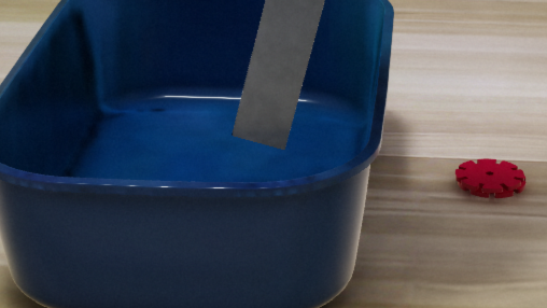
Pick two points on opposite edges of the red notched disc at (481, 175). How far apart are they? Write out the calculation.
Physical size ~ 3.2 cm
Edge pixels: (455, 175), (524, 175)
Size in the image = 524 - 455 = 69 px
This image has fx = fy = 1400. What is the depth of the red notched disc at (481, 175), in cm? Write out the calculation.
Depth = focal length * physical size / size in the image = 1400 * 3.2 / 69 = 64.9 cm
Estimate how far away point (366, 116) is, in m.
0.707
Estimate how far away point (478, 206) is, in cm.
64.3
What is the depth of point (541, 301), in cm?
57.1
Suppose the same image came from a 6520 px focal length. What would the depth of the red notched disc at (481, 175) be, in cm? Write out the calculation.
Depth = focal length * physical size / size in the image = 6520 * 3.2 / 69 = 302.4 cm
